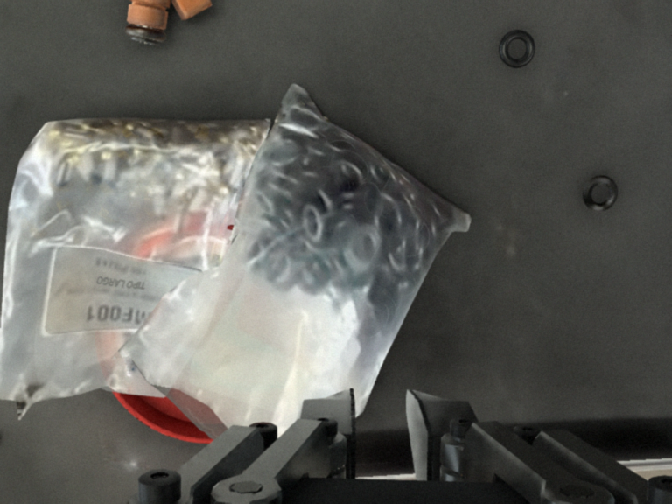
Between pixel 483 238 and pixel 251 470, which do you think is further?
pixel 483 238

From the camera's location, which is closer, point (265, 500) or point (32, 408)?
point (265, 500)

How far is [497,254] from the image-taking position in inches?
12.60

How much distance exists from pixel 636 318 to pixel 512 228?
0.070 m

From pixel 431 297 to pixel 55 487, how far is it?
0.568 feet

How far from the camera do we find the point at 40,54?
283 mm

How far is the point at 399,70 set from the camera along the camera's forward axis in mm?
300

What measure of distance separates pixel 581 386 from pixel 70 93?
241mm

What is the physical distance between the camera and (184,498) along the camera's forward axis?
118 millimetres

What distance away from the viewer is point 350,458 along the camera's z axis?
0.567 ft

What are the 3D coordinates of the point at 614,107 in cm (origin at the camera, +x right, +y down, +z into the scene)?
(11.2, -5.8, 31.3)

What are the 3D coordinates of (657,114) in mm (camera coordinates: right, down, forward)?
(131, -56, 316)

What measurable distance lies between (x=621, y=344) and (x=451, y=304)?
0.079 metres

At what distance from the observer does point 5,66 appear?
28.2 centimetres

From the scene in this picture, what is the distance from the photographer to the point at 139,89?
290 mm

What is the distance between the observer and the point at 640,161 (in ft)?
1.047

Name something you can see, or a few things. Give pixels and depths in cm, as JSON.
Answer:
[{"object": "fuel injector", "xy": [143, 24], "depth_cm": 26.7}]

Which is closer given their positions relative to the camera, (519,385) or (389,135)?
(389,135)
